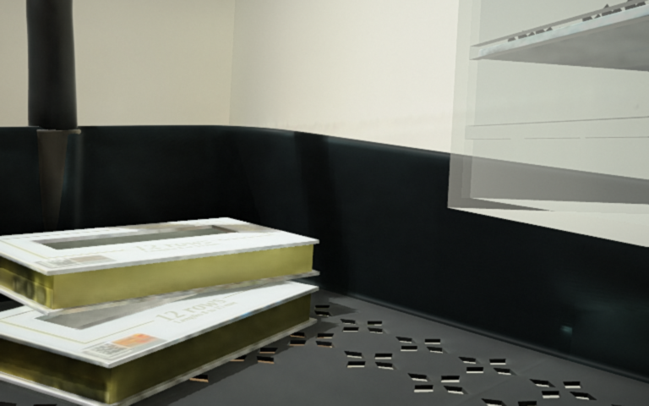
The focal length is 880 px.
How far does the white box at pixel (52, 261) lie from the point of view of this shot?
0.286 metres.
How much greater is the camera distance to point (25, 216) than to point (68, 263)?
0.059 metres.
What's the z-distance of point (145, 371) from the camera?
0.252 metres.
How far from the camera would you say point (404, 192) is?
0.361 metres.
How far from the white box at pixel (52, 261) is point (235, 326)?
0.063 metres.
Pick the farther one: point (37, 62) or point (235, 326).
Point (37, 62).
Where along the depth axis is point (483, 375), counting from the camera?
0.289 metres.
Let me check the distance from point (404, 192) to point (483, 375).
0.097 metres.
